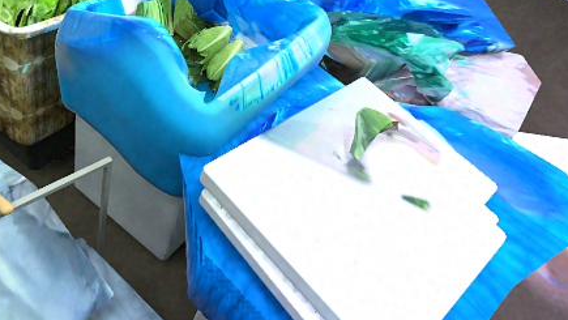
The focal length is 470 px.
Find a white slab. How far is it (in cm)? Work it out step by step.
Location: (342, 231)
Endpoints: (288, 118), (428, 272)
Apparent size = √((428 - 288)² + (272 - 118)²) = 208 px
Physical size ≈ 41.7 cm
Depth = focal length × physical size / apparent size = 470 × 41.7 / 208 = 94.2 cm
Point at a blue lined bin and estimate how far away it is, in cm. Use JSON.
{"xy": [101, 79], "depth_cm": 106.2}
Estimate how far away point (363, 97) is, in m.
1.18
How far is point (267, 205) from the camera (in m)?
0.88
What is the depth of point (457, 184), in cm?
105.9
